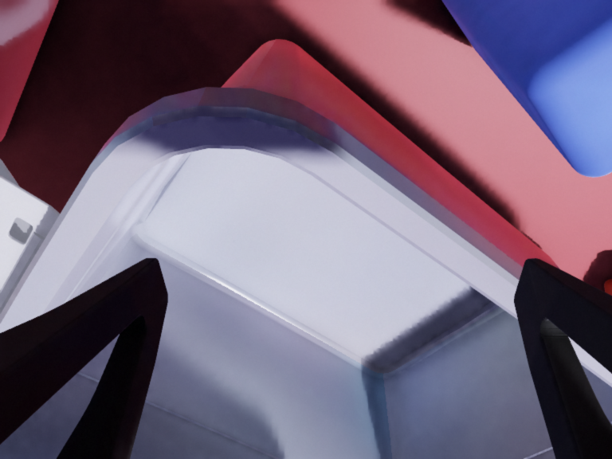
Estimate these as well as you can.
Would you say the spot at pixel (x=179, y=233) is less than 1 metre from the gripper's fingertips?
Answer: yes
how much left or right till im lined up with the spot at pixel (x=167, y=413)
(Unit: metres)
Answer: left by 0.148 metres
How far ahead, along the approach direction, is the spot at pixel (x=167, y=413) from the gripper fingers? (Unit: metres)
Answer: 0.166 metres
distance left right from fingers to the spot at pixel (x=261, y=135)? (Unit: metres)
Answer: left by 0.028 metres
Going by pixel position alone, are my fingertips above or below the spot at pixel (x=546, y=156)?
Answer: below
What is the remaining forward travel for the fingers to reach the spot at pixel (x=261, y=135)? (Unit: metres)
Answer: 0.072 metres
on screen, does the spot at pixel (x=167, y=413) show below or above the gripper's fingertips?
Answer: below
